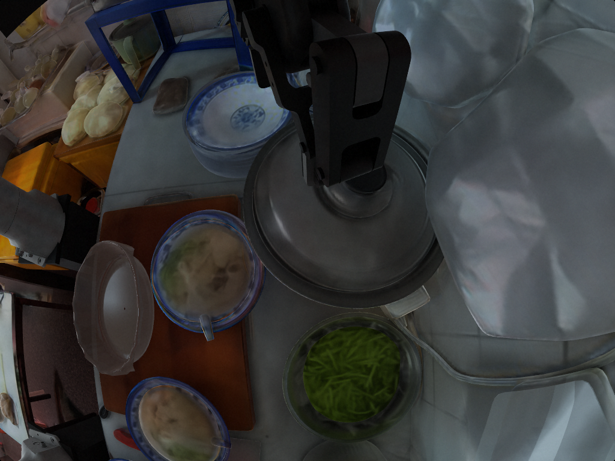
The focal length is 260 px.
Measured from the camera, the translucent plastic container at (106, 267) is 0.382 m away.
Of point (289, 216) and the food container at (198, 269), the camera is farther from the food container at (198, 269).
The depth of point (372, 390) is 0.345 m.
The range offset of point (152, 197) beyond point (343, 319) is 0.082 m.
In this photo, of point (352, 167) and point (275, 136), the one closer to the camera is point (352, 167).
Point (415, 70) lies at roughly 0.196 m from the camera.
